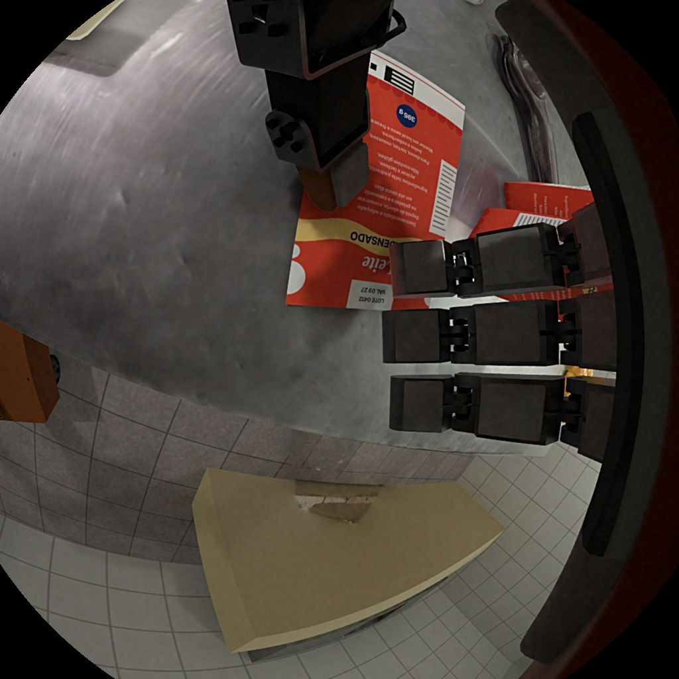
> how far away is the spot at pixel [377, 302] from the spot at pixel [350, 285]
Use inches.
~0.9 inches
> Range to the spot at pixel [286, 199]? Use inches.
~4.8 inches
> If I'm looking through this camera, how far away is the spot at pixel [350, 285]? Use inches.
~6.0 inches
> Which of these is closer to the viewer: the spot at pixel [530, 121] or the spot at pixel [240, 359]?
The spot at pixel [240, 359]
